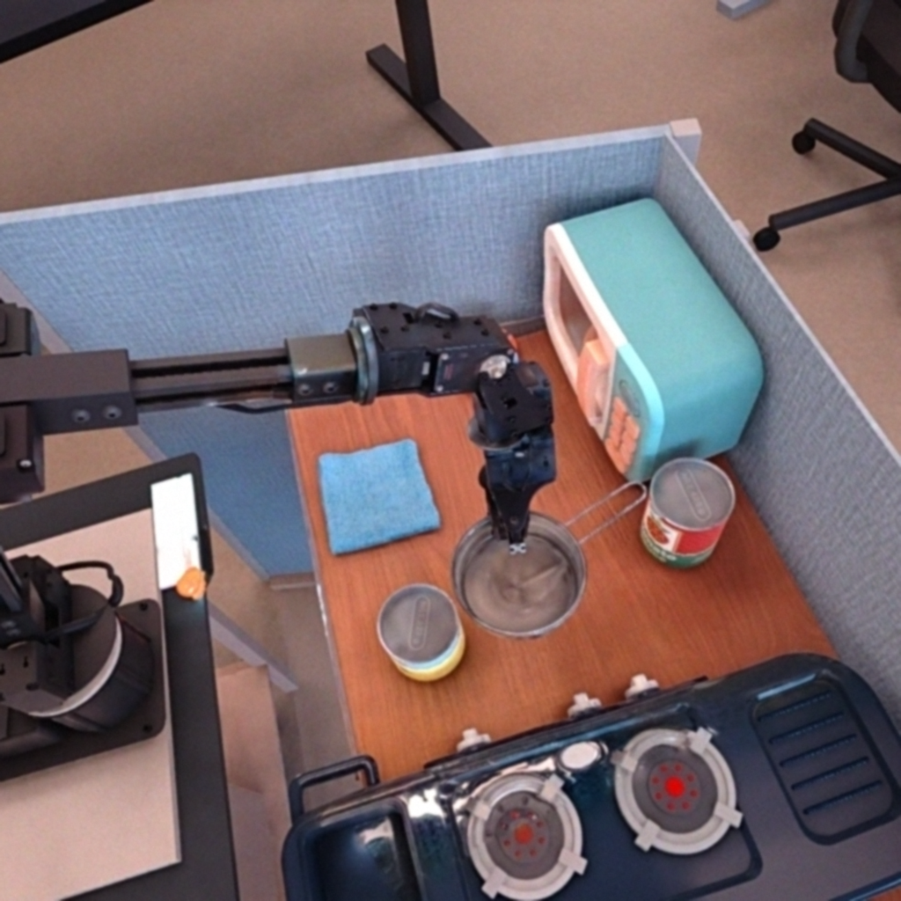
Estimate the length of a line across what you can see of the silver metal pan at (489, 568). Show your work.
Actual size ≈ 8.0 cm
Edges: (543, 513), (568, 617)
Size in pixels = √((568 − 543)² + (617 − 513)²) = 107 px
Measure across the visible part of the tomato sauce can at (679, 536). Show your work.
Actual size ≈ 6.2 cm
Edges: (641, 524), (713, 548)
Size in pixels = √((713 − 641)² + (548 − 524)²) = 76 px
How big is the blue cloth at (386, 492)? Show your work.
Actual size ≈ 10.3 cm
Edges: (323, 505), (428, 485)
Size in pixels = √((428 − 323)² + (505 − 485)²) = 107 px
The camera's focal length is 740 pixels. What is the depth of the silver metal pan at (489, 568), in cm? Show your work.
Distance = focal length × actual size ÷ size in pixels = 740 × 8.0 ÷ 107 = 55.3 cm
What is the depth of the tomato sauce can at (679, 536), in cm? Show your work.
Distance = focal length × actual size ÷ size in pixels = 740 × 6.2 ÷ 76 = 60.4 cm
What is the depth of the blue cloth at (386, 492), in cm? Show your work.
Distance = focal length × actual size ÷ size in pixels = 740 × 10.3 ÷ 107 = 71.2 cm
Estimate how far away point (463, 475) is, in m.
0.725
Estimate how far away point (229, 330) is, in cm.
83.7
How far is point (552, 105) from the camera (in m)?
2.129
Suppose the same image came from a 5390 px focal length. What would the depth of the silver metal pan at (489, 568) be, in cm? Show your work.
Distance = focal length × actual size ÷ size in pixels = 5390 × 8.0 ÷ 107 = 403.0 cm
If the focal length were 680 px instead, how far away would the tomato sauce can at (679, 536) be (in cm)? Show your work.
Distance = focal length × actual size ÷ size in pixels = 680 × 6.2 ÷ 76 = 55.5 cm
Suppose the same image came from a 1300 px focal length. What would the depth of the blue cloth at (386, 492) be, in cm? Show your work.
Distance = focal length × actual size ÷ size in pixels = 1300 × 10.3 ÷ 107 = 125.1 cm
